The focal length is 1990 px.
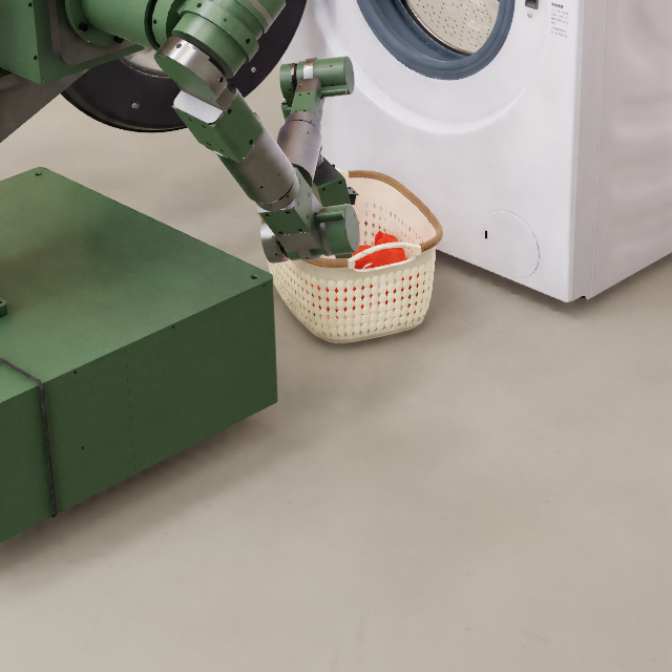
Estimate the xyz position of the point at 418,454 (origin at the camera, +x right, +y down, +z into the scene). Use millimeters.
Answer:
(110, 158, 2667)

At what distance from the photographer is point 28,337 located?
2.48 metres

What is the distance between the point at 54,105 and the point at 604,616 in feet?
5.92

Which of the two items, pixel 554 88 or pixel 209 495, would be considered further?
pixel 554 88

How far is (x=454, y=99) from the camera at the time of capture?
299.6cm

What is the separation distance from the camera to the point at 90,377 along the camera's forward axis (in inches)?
95.77

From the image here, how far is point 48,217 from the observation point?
2.78 meters

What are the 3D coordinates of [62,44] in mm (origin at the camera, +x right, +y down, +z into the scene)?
(-320, -341, 2331)

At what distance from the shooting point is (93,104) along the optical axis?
2.92 metres

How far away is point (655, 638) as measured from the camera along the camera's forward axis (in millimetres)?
2311

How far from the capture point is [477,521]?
2527 mm

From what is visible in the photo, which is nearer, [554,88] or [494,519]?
[494,519]

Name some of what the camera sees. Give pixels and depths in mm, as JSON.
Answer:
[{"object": "laundry basket", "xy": [337, 274], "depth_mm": 2848}]

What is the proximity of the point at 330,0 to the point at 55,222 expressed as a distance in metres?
0.63

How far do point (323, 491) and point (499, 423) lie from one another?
28.8 cm

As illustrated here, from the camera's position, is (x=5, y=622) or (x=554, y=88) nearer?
(x=5, y=622)

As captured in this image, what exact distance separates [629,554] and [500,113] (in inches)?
30.14

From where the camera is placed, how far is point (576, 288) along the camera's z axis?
296.9cm
